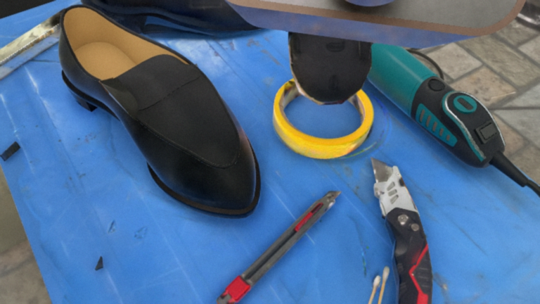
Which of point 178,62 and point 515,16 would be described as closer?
point 515,16

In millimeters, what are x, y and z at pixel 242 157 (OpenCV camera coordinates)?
(-23, 5, 370)

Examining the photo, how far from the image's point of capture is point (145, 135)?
15.00 inches

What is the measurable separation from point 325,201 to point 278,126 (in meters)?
0.091

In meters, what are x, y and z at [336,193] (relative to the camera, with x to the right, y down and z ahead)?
(0.060, 0.037, 0.401)

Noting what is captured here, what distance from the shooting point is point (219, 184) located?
0.359 meters

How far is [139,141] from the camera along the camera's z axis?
38.7 cm

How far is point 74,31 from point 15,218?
0.569 m

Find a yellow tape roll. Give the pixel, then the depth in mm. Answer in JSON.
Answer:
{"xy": [301, 140], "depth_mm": 416}

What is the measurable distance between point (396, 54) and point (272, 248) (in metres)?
0.233

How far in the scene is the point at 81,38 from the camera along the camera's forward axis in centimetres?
47.9

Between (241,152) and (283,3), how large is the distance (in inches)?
7.07

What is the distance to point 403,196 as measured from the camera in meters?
0.390

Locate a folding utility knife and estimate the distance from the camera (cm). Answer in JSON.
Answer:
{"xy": [392, 206], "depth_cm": 38.5}

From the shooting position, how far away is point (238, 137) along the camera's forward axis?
37.8 centimetres

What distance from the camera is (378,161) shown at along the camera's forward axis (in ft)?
1.378

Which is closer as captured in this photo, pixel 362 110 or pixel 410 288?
pixel 410 288

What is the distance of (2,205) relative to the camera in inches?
32.91

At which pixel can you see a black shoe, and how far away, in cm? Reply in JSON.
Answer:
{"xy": [170, 122], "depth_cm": 38.1}

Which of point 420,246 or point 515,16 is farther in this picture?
point 420,246
